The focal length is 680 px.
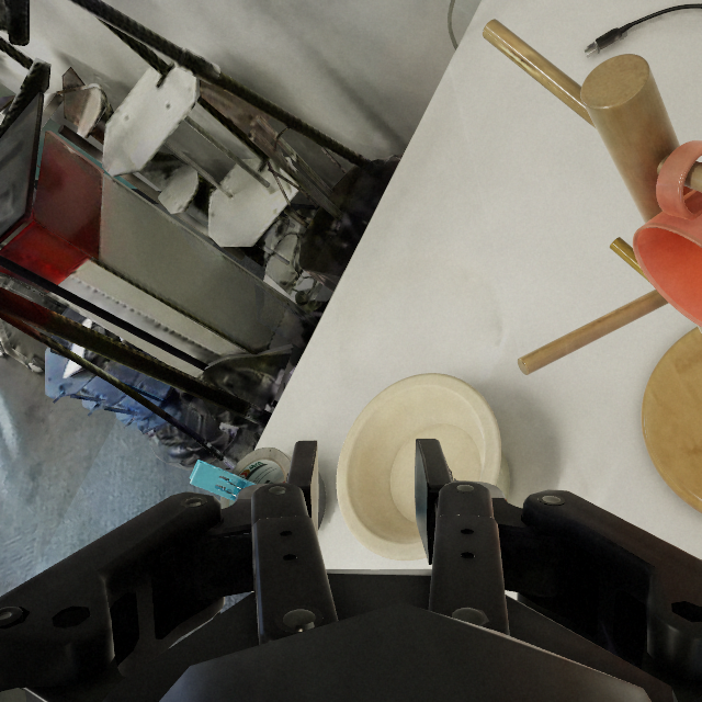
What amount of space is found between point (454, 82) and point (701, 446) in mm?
540

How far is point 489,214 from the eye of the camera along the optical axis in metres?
0.705

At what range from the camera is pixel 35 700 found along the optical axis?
0.103m

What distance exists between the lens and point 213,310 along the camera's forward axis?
1.407m

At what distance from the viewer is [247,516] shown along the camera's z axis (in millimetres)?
155

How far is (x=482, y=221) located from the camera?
0.708 meters

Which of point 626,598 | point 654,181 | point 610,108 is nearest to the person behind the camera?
point 626,598

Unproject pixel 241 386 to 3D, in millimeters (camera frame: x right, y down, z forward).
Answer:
(-225, 73, 1393)

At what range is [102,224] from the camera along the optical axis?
1235mm

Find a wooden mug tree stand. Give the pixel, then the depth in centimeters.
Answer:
(630, 144), 23.8 centimeters

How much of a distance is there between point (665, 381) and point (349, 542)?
0.315 meters

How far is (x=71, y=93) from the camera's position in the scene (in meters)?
1.742

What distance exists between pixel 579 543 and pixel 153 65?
146.4 centimetres

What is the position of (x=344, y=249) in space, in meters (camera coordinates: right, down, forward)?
(-0.011, -0.193, 1.287)

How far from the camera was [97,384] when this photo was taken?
6.685ft

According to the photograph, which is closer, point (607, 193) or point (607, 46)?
point (607, 193)

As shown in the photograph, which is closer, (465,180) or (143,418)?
(465,180)

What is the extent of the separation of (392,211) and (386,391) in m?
0.277
